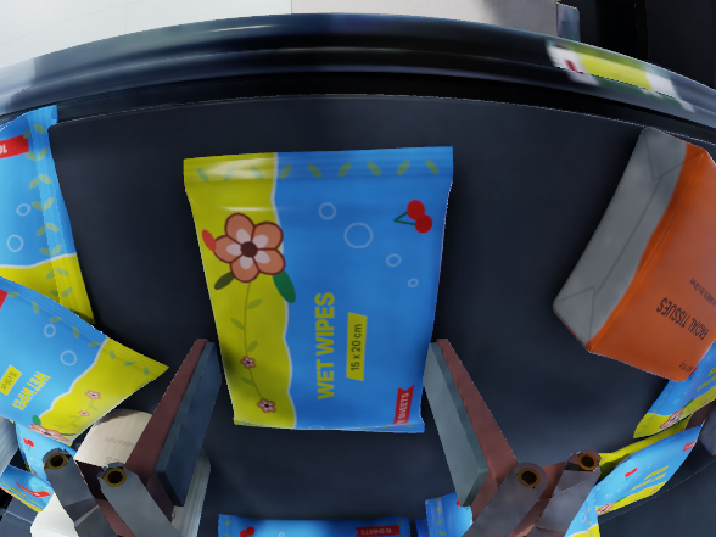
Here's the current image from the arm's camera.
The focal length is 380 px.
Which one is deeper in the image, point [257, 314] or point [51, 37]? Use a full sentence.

Checking point [51, 37] against point [257, 314], the farther from the camera turns out to be point [51, 37].

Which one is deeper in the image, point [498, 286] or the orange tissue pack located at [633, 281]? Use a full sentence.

Checking the orange tissue pack located at [633, 281] against point [498, 286], the farther from the camera turns out to be point [498, 286].

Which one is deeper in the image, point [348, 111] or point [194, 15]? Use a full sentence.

Checking point [194, 15] against point [348, 111], the farther from the camera turns out to be point [194, 15].

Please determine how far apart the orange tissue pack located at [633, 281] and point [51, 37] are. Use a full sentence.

As the crow flies, the orange tissue pack located at [633, 281] to point [51, 37] is 1497 millimeters.

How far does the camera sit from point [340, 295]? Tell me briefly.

The camera is separated from point [340, 295] by 127 millimeters.

